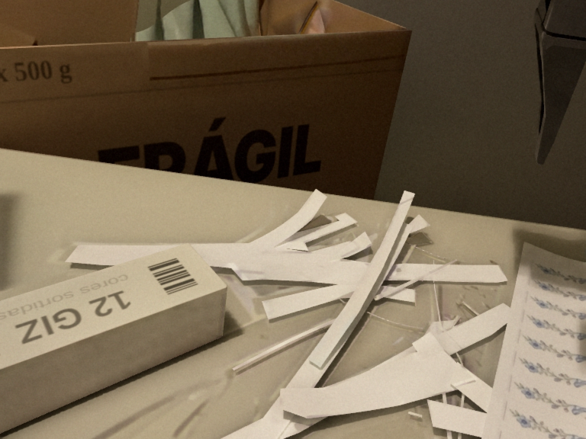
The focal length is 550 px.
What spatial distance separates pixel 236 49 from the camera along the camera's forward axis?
0.57 m

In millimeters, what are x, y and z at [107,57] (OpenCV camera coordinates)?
(-173, -152, 518)

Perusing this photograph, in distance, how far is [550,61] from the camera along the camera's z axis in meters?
0.26

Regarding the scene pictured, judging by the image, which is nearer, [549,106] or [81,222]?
[549,106]

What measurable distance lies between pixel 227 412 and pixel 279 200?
213mm

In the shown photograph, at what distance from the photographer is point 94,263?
35.9cm

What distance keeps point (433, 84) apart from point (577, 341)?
51.69 inches

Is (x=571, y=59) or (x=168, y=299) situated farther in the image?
(x=168, y=299)

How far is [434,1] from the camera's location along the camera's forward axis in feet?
4.70

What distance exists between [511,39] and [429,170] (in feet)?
1.41

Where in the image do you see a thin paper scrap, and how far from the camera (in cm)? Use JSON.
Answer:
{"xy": [253, 358], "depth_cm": 30.3}

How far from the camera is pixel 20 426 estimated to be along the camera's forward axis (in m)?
0.26

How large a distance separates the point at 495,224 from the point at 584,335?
0.446 ft

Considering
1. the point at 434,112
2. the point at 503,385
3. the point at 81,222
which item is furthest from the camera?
the point at 434,112

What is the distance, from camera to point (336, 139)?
700mm

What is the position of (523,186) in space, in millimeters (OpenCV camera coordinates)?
(704, -102, 1692)

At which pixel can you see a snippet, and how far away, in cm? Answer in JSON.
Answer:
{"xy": [459, 420], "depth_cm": 27.7}

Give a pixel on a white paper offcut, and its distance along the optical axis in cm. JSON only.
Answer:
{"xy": [355, 391], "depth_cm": 28.5}

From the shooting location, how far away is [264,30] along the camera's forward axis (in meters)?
0.90

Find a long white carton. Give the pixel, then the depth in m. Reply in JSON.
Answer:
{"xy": [80, 356], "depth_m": 0.259}

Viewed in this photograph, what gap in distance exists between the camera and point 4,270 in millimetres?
354
